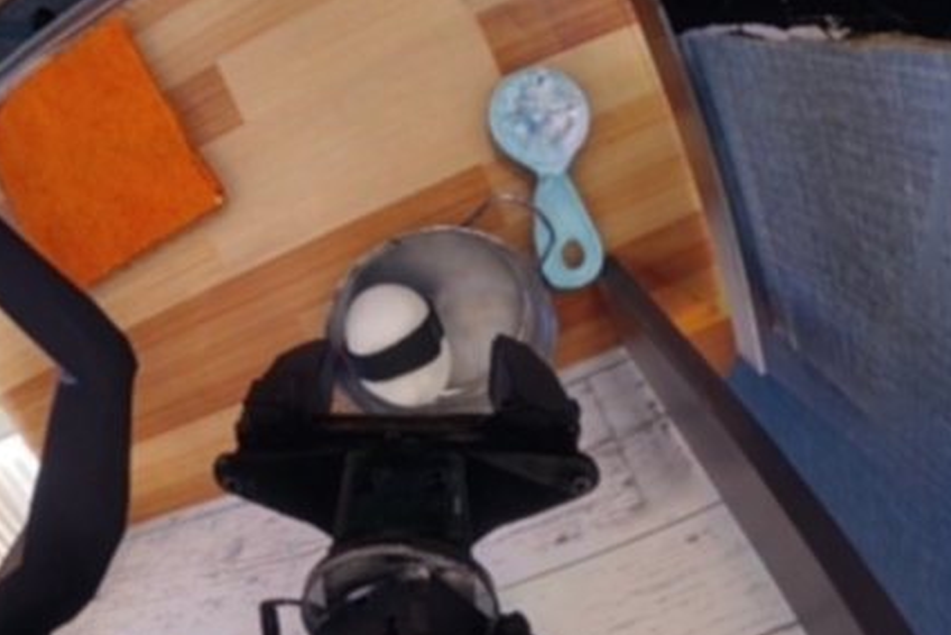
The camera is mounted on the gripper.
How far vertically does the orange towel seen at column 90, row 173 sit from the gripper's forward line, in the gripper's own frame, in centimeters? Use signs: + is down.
-6.2

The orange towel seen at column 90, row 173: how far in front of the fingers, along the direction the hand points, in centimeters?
5.9

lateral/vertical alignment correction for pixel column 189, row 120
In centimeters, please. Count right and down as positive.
(-9.7, -8.3)

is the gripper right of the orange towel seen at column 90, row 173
yes

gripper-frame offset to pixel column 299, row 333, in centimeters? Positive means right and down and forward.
(-5.2, 1.7, 6.8)

